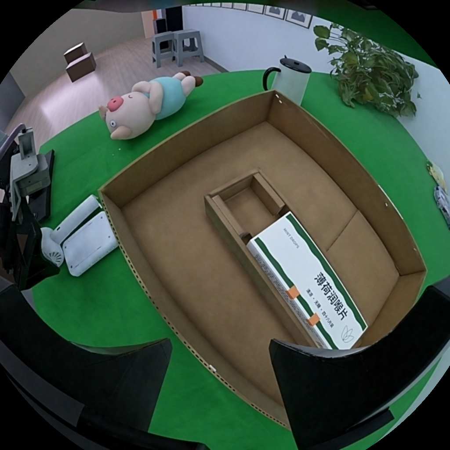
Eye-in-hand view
Q: Tell me which is closer to the gripper: point (252, 140) or the pink plush pig at (165, 98).
A: point (252, 140)
Q: gripper pushed 20 cm where it points... still short of point (69, 241)? Write 1 for yes and 0 for no.
A: 0
Q: Tell me the sideways offset of point (69, 241) relative to the end effector.
A: 24.9 cm to the left
Q: How far ahead of the fingertips, in the direction they point, is point (415, 268)?
A: ~8.7 cm
Q: Point (415, 268), relative to the gripper: left side or right side?
A: right
Q: Which direction, up or down in its own view, must the hand go to point right at point (69, 241)?
A: up
